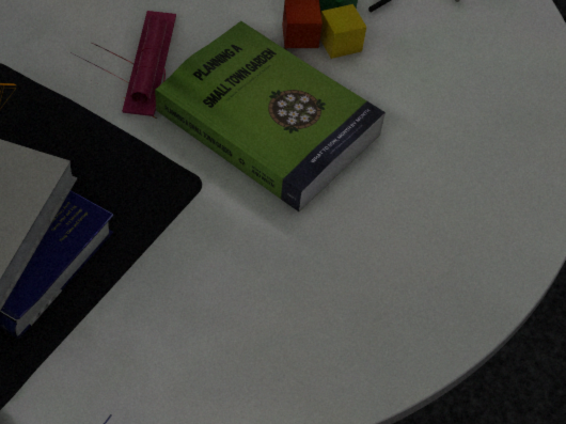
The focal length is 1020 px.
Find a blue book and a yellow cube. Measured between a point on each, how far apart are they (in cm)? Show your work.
Blue book: pixel (91, 228), depth: about 123.8 cm
Yellow cube: pixel (346, 40), depth: about 145.1 cm
Difference across the image: about 42.6 cm
Depth difference = 145.1 - 123.8 = 21.3 cm
Straight-line distance = sqrt(difference across the image^2 + depth difference^2) = sqrt(42.6^2 + 21.3^2) = 47.6 cm
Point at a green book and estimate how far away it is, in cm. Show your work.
Pixel: (300, 107)
Edges: (191, 55), (348, 166)
Size in pixels = sqrt((348 - 191)^2 + (166 - 55)^2) = 192 px
Real size: about 26.2 cm
Depth = focal length * real size / size in pixels = 1020 * 26.2 / 192 = 139.2 cm
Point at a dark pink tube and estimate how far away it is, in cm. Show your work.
Pixel: (152, 30)
Edges: (134, 59), (164, 67)
Size in pixels = sqrt((164 - 134)^2 + (67 - 59)^2) = 31 px
Real size: about 4.4 cm
Depth = focal length * real size / size in pixels = 1020 * 4.4 / 31 = 144.8 cm
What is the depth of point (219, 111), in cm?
134.8
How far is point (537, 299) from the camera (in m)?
1.25
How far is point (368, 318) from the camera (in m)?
1.22
